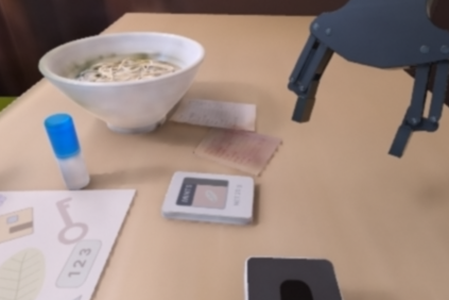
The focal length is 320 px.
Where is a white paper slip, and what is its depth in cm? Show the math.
Location: (190, 107)
Opposite edges: (177, 110), (255, 118)
Span in the image = √((255 - 177)² + (118 - 110)²) = 78 px
Physical span ≈ 12.1 cm
Depth = focal length × physical span / span in the image = 320 × 12.1 / 78 = 49.6 cm
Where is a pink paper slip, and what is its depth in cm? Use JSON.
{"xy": [242, 152], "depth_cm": 40.4}
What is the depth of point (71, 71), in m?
0.44
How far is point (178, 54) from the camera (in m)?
0.48
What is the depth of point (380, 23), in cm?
20.4
